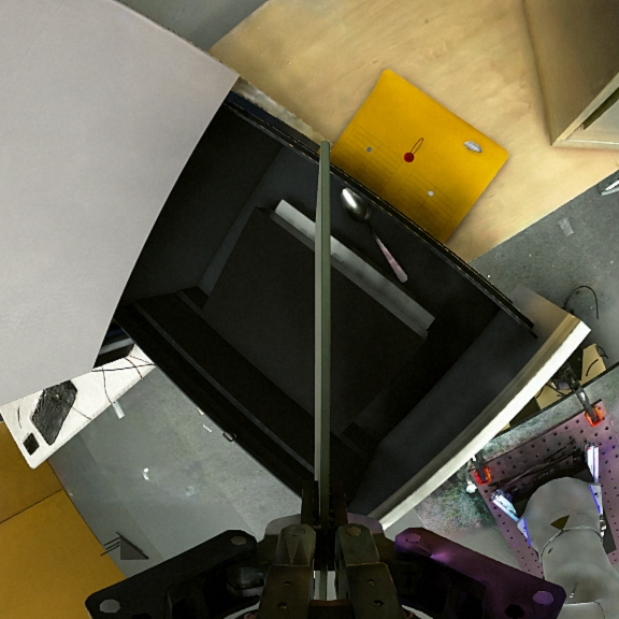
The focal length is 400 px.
the light grey bar located at column 351, row 253 left or right of hand = Right
wrist cam up-down from the gripper's centerline to the light grey bar located at column 351, row 253 = Up: 138 millimeters
gripper approach offset of the light grey bar located at column 351, row 253 = 397 millimeters
